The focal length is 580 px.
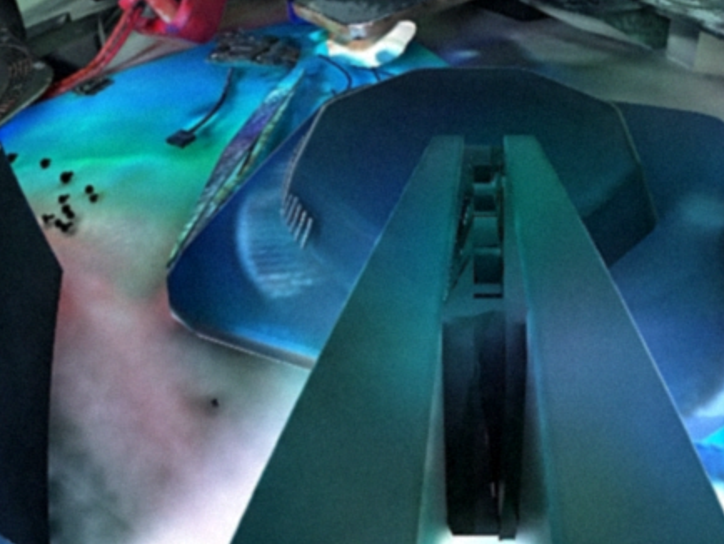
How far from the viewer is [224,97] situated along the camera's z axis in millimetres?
233

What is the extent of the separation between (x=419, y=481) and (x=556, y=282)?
19mm

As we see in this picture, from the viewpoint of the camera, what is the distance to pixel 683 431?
0.078 feet

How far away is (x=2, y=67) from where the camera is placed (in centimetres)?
27.8

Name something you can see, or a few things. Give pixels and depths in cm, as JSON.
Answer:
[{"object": "small dark circuit board", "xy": [272, 52], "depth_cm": 25.5}]

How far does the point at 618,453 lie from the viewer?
0.077 ft

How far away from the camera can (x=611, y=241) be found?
0.407ft

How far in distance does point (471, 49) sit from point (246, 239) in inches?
6.26

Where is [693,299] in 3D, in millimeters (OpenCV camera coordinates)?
(74, 7, 114)

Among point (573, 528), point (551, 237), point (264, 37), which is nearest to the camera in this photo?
point (573, 528)

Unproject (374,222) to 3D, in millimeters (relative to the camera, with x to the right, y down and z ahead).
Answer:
(3, -11, 124)

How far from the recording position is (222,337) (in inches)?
5.11

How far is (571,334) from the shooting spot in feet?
0.105

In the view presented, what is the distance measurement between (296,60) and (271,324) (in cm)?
17.2

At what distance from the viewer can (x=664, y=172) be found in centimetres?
15.0

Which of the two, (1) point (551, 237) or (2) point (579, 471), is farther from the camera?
(1) point (551, 237)

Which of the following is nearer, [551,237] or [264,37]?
[551,237]

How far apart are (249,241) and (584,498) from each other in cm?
13.6
